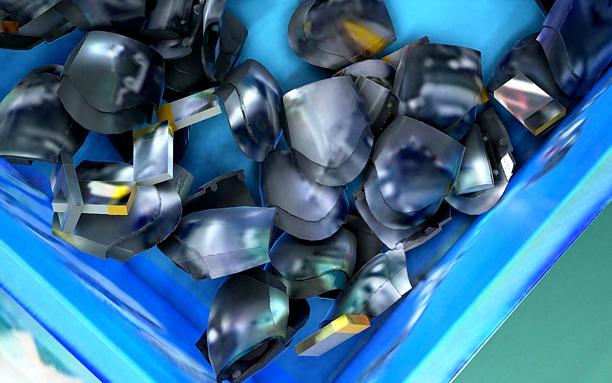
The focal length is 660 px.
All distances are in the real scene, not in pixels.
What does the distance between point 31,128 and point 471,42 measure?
261 mm

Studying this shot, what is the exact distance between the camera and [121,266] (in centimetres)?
40.7

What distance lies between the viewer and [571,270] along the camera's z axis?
1.333ft

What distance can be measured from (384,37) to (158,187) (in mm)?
166

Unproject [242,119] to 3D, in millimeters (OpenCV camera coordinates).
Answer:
(-35, -39, 360)

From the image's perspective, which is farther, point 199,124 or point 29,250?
point 199,124

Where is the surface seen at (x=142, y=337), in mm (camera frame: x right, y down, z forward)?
(-83, 74, 336)

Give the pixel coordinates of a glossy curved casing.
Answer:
(242,327)

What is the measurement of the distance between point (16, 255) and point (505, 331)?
283mm

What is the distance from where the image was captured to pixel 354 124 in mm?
376

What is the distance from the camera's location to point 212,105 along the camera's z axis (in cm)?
35.8

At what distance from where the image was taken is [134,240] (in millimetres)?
324

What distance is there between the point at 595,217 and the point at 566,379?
15.6cm

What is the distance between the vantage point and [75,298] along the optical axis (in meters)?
0.316

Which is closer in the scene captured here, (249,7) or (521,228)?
(521,228)

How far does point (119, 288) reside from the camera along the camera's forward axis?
0.372 metres

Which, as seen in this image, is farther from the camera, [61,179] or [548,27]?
[548,27]

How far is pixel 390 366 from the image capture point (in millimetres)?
331
